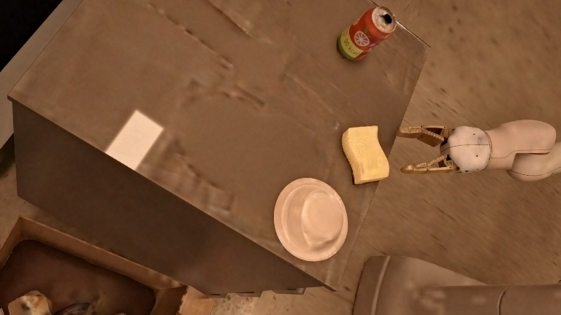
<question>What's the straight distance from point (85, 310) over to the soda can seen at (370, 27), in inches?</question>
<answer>~40.0 inches</answer>
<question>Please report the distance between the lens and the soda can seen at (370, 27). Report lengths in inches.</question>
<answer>~38.1 inches</answer>
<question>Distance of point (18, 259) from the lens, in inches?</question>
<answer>~53.4 inches</answer>
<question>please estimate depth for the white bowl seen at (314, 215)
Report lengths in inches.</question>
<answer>~35.0 inches</answer>
